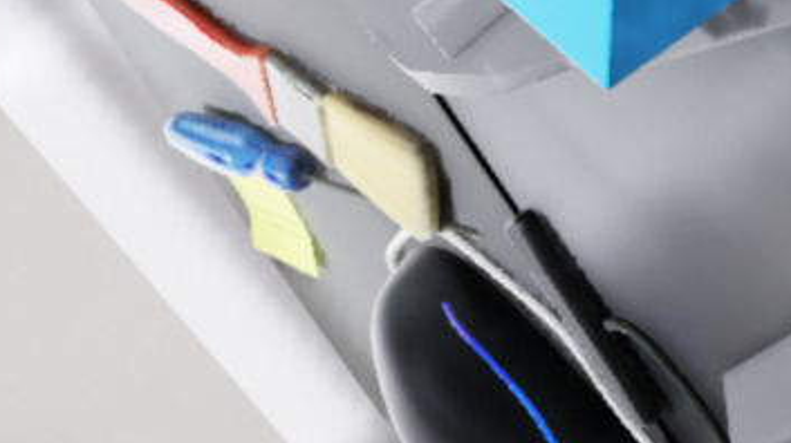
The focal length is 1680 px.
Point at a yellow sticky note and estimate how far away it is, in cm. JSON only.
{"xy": [261, 200], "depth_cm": 68.0}
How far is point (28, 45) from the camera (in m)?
0.828
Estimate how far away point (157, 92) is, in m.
0.702
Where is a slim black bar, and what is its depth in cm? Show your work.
Position in the image: (641, 408)
Edge pixels: (515, 215), (649, 425)
Size in pixels = sqrt((649 - 515)^2 + (425 - 215)^2) = 249 px
Real size ≈ 7.8 cm
Distance from the camera = focal length * real size / size in pixels = 1680 * 7.8 / 249 = 52.6 cm
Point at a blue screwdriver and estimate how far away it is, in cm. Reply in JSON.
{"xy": [243, 159], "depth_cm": 61.9}
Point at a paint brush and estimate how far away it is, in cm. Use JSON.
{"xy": [366, 157], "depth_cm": 54.4}
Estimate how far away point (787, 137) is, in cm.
37.7
